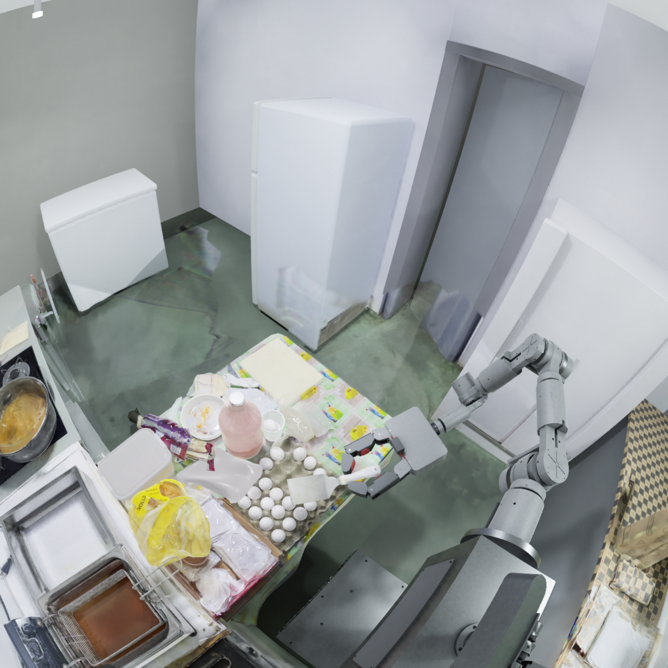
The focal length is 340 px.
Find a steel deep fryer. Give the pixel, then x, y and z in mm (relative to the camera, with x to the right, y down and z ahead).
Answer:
(13, 525), at (-971, 582, 599)

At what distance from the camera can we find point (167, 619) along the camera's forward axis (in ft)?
1.731

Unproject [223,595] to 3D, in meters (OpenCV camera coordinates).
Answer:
(-0.290, 0.687, 0.689)

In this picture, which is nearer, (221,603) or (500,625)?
(500,625)

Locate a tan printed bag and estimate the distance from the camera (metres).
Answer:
[628,539], 0.744 metres

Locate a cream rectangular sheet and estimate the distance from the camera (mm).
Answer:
(286,372), 1345 mm

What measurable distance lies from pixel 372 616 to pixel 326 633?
199 millimetres

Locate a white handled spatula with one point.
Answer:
(323, 487)

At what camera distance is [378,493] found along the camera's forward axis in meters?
0.833

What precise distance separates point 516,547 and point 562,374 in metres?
0.490

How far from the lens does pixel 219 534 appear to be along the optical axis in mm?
835

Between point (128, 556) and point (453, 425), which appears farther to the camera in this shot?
point (453, 425)

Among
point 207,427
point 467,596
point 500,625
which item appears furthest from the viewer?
point 207,427

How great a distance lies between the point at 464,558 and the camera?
0.435m

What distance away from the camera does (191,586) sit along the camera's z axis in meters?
0.740

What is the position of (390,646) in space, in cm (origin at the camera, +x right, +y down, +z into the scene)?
(8.4, 46.9, 36.1)

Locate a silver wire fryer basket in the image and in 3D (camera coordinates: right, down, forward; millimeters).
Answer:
(147,601), at (-443, 634, 557)

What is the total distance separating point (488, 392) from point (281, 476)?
698mm

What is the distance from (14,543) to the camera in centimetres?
54.6

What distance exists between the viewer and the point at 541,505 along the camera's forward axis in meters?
0.539

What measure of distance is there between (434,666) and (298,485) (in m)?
0.628

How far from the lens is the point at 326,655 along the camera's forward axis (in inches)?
35.87
